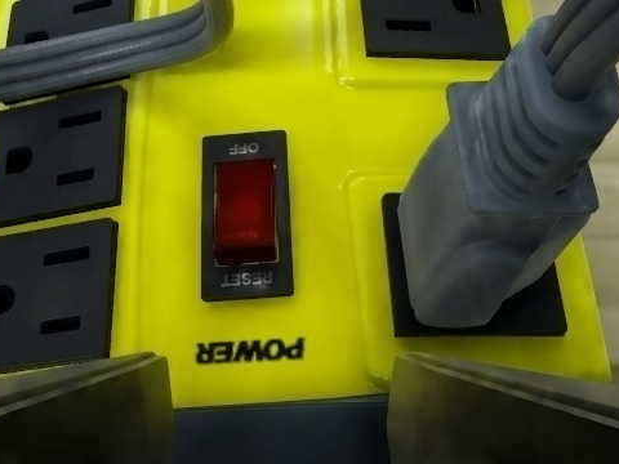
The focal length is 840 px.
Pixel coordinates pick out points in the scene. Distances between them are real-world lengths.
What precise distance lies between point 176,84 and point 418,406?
103mm

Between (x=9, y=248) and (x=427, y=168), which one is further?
(x=9, y=248)

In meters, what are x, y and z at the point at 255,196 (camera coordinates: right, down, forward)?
(-0.009, -0.006, 0.147)

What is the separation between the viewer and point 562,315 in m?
0.14

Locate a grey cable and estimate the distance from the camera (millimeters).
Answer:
(68, 54), 154 millimeters

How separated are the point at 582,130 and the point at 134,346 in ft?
0.26

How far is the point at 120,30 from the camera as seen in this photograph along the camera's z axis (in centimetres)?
15.5

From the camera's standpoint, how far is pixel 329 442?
124 mm

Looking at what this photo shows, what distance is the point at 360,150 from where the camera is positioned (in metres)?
0.15

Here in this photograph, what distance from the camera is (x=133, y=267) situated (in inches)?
5.61

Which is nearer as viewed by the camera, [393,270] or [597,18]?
[597,18]

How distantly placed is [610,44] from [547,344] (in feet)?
0.21

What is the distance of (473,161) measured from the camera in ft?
0.34

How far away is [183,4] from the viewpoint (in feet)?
0.56

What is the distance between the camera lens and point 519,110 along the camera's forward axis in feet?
0.31

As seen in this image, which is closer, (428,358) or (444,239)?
(428,358)

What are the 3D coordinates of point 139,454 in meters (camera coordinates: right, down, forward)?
(-0.015, 0.019, 0.071)
